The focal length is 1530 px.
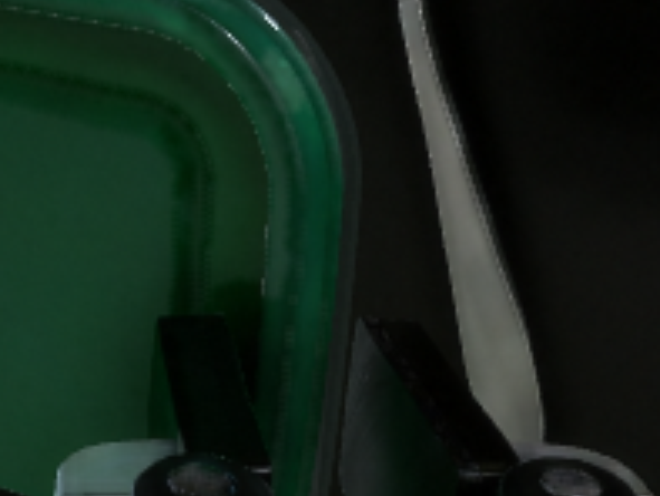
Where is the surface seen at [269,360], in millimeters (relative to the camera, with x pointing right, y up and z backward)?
(-7, -12, -165)

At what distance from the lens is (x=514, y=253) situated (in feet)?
1.006

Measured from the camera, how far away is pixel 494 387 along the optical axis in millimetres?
312

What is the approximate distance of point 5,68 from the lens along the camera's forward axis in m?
0.174

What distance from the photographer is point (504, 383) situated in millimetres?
311

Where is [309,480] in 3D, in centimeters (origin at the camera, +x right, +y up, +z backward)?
(-0.2, -2.6, -17.4)

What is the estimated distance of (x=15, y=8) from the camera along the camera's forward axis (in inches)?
6.48

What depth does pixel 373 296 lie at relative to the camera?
1.063 ft

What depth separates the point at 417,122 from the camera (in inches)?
12.20

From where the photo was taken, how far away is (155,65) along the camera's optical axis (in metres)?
0.164

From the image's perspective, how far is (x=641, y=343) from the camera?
11.75 inches
